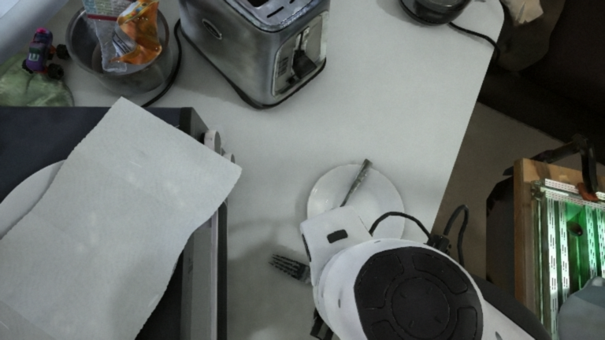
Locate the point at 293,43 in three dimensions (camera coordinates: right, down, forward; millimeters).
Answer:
(-13, -188, 476)

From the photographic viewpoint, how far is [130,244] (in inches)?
11.92

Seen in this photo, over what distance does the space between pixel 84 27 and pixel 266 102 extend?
323 mm

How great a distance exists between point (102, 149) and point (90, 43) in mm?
351

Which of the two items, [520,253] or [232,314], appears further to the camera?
[520,253]

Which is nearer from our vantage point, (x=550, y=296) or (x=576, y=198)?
(x=550, y=296)

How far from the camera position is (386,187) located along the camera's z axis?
0.568 metres

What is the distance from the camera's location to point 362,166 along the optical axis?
1.861ft

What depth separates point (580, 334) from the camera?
1.584ft

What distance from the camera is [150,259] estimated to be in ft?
0.981

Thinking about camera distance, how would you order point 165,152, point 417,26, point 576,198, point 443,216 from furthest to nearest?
point 443,216, point 417,26, point 576,198, point 165,152

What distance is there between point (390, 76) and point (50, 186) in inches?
22.96

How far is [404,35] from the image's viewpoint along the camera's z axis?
68.8cm

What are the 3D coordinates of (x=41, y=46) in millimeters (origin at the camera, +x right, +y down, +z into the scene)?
(-430, -203, 528)

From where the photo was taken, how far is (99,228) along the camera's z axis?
0.301 meters

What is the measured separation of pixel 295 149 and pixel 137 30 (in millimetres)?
305

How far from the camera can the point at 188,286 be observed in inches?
12.93
